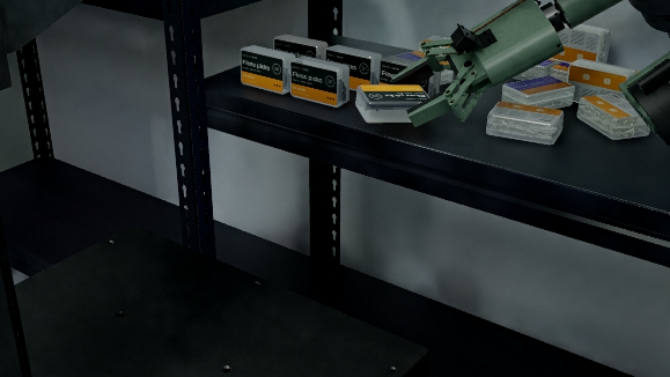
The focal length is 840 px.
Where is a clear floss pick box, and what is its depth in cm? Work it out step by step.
Location: (521, 119)
Edges: (487, 117), (562, 128)
Apparent size = sqrt((562 - 487)^2 + (128 - 117)^2) = 76 px
Actual size: about 9.5 cm
Distance = focal length * actual size / apparent size = 840 * 9.5 / 76 = 105.0 cm
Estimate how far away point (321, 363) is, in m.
0.998
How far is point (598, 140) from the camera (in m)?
1.072
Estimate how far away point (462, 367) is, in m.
1.424
